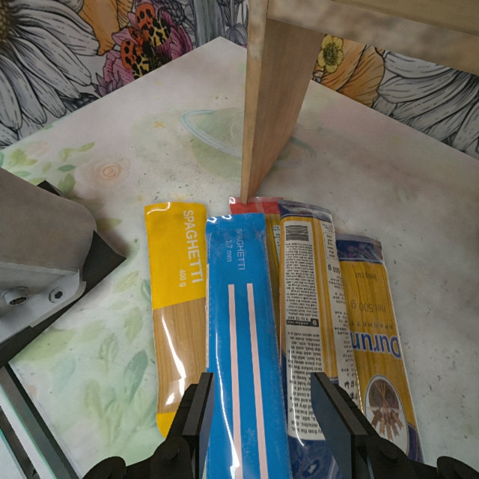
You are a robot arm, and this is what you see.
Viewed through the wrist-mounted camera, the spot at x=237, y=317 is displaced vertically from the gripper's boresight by 1 centimetre up.
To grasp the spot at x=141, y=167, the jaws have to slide left.
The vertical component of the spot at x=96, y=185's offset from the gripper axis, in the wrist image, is 18 centimetres up.
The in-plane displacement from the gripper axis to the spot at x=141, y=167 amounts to 18 centimetres left and 22 centimetres up.
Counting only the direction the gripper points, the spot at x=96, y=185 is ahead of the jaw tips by 19 centimetres.
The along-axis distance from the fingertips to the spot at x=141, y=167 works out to 20 centimetres.
